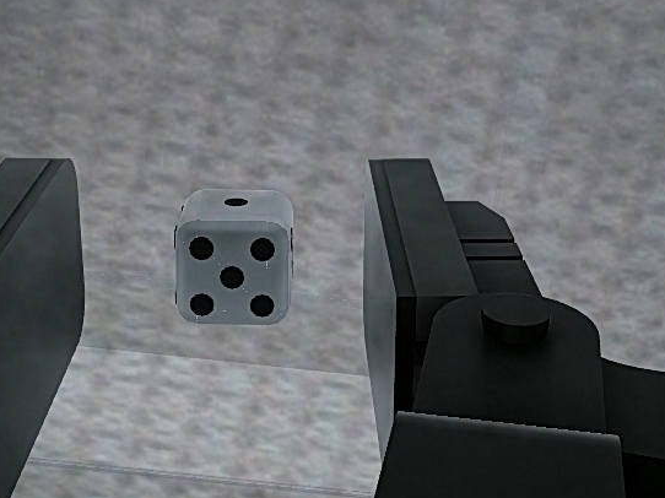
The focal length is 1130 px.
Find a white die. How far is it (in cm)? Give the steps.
Location: (237, 285)
Edge pixels: (233, 190), (233, 325)
Span in pixels = 325 - 190 = 135 px
True span ~ 1.8 cm
Distance from the camera = focal length * true span / span in pixels = 1130 * 1.8 / 135 = 15.1 cm
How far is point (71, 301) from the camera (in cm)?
12.4
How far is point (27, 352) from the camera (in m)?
0.106
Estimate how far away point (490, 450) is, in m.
0.059
